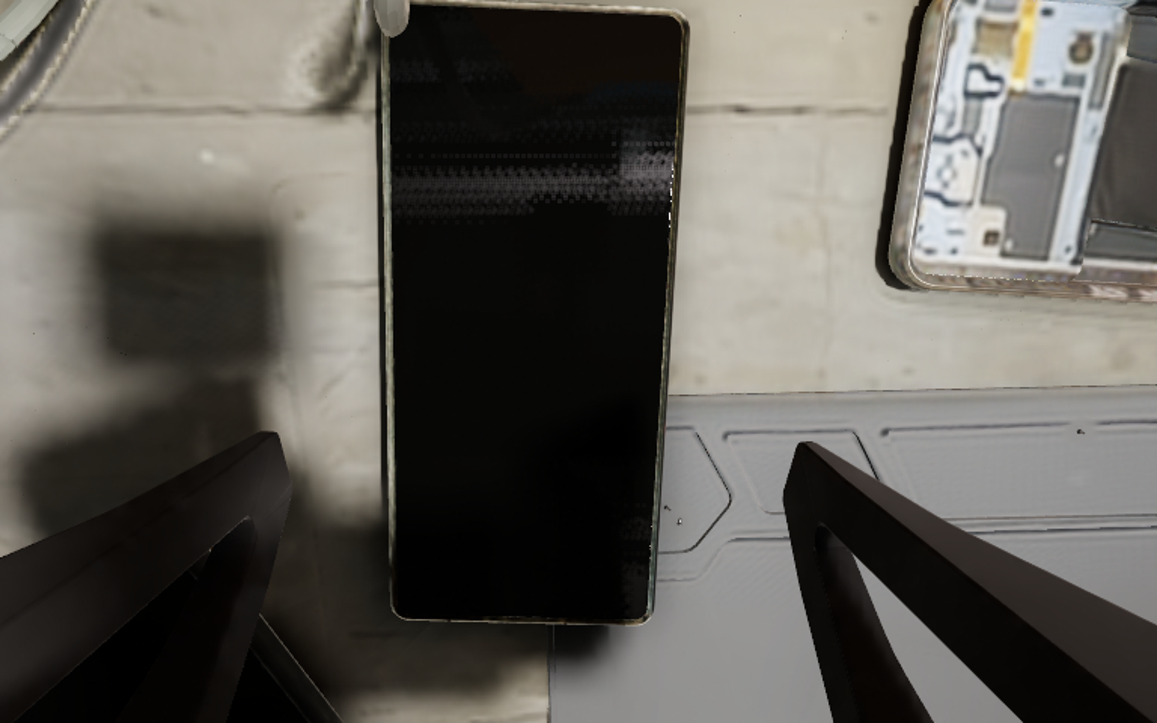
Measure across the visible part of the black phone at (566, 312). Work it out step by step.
Physical size ≈ 7.6 cm
Edge pixels: (385, 308), (673, 315)
Size in pixels = √((673 - 385)² + (315 - 308)²) = 288 px
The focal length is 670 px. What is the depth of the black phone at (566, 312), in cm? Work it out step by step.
Depth = focal length · physical size / size in pixels = 670 · 7.6 / 288 = 17.7 cm
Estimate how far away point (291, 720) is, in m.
0.201
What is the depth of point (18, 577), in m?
0.066
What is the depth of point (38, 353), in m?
0.188
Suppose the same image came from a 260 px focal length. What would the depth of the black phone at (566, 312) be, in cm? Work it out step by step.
Depth = focal length · physical size / size in pixels = 260 · 7.6 / 288 = 6.9 cm
